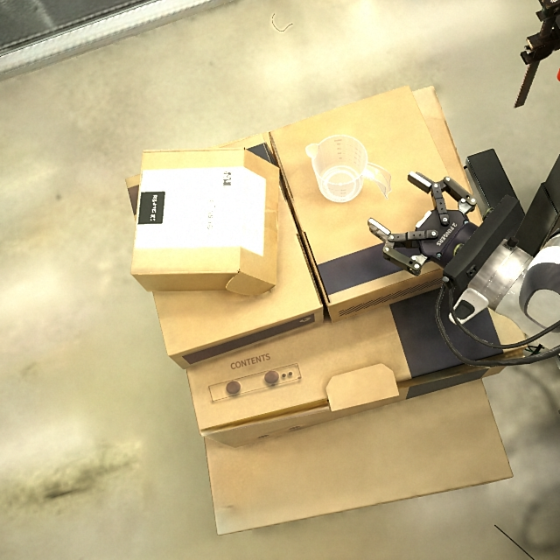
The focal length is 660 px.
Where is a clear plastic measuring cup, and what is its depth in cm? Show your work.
Location: (337, 157)
Edge pixels: (346, 135), (350, 199)
Size in pixels = √((350 - 346)² + (199 - 135)²) = 64 px
Real size ≈ 9.7 cm
Distance = focal length · real size / size in pixels = 660 · 9.7 / 64 = 100.0 cm
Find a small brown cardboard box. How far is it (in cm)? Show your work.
Location: (234, 197)
Edge pixels: (136, 217), (278, 222)
Size in pixels = √((278 - 136)² + (222 - 217)²) = 142 px
Real size ≈ 21.2 cm
Distance = focal length · real size / size in pixels = 660 · 21.2 / 142 = 98.5 cm
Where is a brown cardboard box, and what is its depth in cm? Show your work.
Location: (451, 423)
Edge pixels: (211, 488), (497, 428)
Size in pixels = √((497 - 211)² + (488 - 428)²) = 292 px
Real size ≈ 56.3 cm
Distance = focal length · real size / size in pixels = 660 · 56.3 / 292 = 127.3 cm
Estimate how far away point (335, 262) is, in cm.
100.4
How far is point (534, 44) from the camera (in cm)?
100.3
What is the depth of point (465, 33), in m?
1.931
